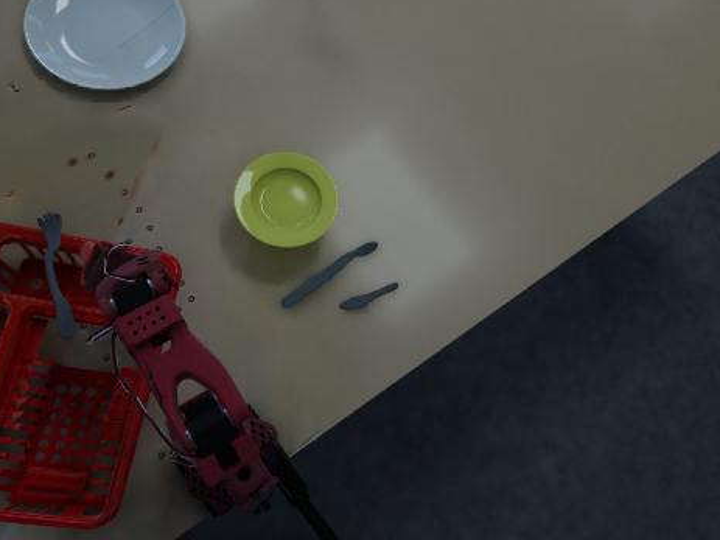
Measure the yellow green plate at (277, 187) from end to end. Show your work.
Physical size ≈ 12.8 cm
Edges: (233, 199), (339, 199)
Apparent size = 339 - 233 = 106 px
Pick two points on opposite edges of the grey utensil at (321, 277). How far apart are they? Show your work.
Physical size ≈ 14.7 cm
Edges: (281, 304), (375, 241)
Apparent size = √((375 - 281)² + (304 - 241)²) = 113 px
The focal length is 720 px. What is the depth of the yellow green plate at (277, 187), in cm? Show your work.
Depth = focal length · physical size / apparent size = 720 · 12.8 / 106 = 86.9 cm
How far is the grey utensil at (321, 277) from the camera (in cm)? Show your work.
Depth = focal length · physical size / apparent size = 720 · 14.7 / 113 = 93.7 cm
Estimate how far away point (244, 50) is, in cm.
102.1
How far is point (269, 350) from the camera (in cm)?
88.9
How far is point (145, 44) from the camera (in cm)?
98.1
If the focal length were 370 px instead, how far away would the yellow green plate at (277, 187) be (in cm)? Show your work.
Depth = focal length · physical size / apparent size = 370 · 12.8 / 106 = 44.7 cm
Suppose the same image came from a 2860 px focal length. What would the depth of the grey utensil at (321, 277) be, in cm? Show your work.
Depth = focal length · physical size / apparent size = 2860 · 14.7 / 113 = 372.1 cm
